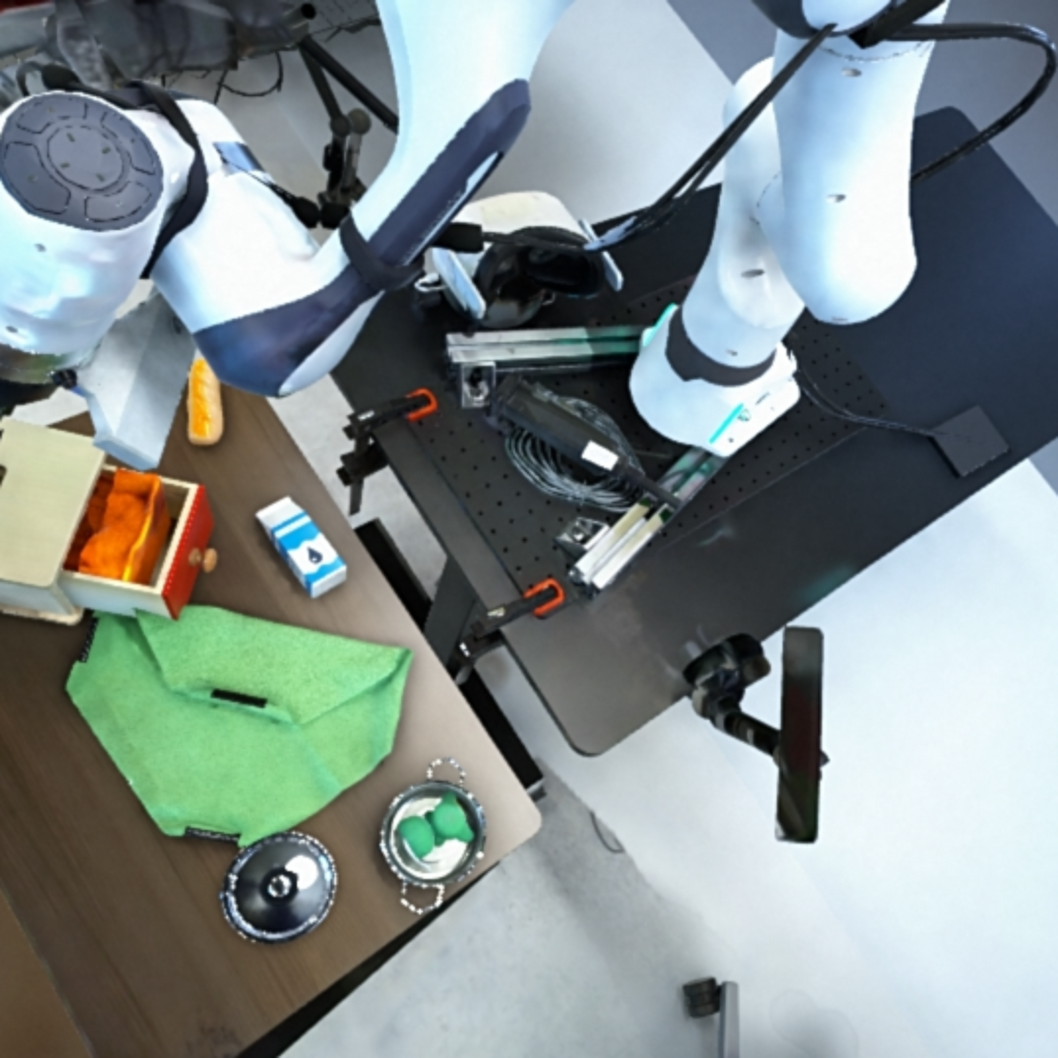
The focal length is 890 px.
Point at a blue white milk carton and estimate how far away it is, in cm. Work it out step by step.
Position in the image: (292, 545)
Opposite edges: (273, 505), (333, 587)
Size in pixels = √((333 - 273)² + (587 - 505)²) = 102 px
Actual size ≈ 10.7 cm
Distance from the camera = focal length · actual size / size in pixels = 890 · 10.7 / 102 = 93.4 cm
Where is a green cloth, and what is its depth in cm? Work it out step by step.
Position in the image: (181, 728)
Opposite edges: (69, 694), (380, 760)
Size in pixels = √((380 - 69)² + (760 - 694)²) = 318 px
Actual size ≈ 28.9 cm
Distance from the camera = focal length · actual size / size in pixels = 890 · 28.9 / 318 = 80.9 cm
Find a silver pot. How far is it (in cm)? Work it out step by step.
Position in the image: (459, 854)
Opposite edges: (393, 800), (469, 869)
Size in pixels = √((469 - 393)² + (869 - 800)²) = 103 px
Actual size ≈ 9.9 cm
Distance from the camera = focal length · actual size / size in pixels = 890 · 9.9 / 103 = 85.5 cm
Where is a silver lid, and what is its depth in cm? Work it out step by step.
Position in the image: (276, 883)
Opposite edges: (279, 832), (279, 943)
Size in pixels = 943 - 832 = 111 px
Actual size ≈ 9.7 cm
Distance from the camera = focal length · actual size / size in pixels = 890 · 9.7 / 111 = 77.8 cm
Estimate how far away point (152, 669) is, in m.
0.865
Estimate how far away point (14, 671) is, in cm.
83.0
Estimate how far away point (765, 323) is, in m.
0.886
